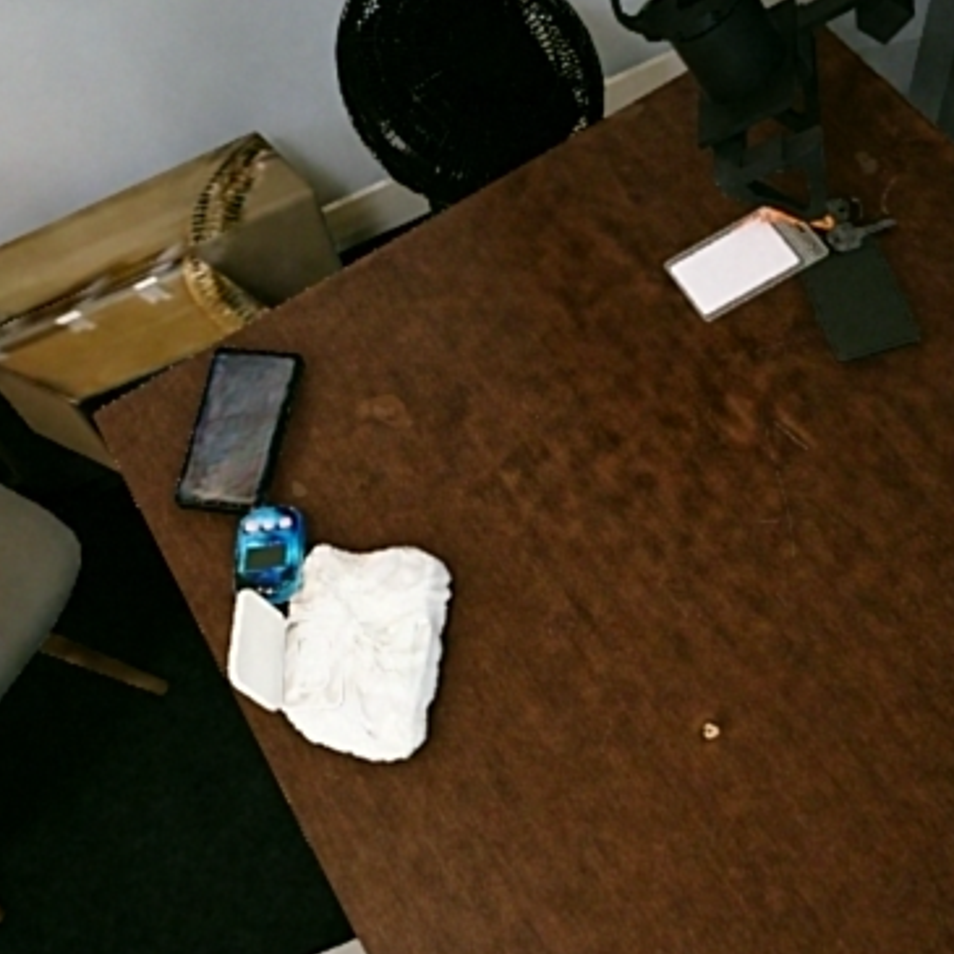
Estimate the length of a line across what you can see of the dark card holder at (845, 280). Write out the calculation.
Actual size ≈ 6.5 cm
Edge pixels: (810, 300), (896, 282)
Size in pixels = √((896 − 810)² + (300 − 282)²) = 88 px
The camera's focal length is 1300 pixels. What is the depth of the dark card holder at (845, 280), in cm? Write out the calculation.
Distance = focal length × actual size ÷ size in pixels = 1300 × 6.5 ÷ 88 = 96.0 cm
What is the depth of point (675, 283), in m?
1.044
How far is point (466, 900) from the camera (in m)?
0.879
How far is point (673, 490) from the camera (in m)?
0.972
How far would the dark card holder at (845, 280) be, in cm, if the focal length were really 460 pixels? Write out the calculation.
Distance = focal length × actual size ÷ size in pixels = 460 × 6.5 ÷ 88 = 34.0 cm
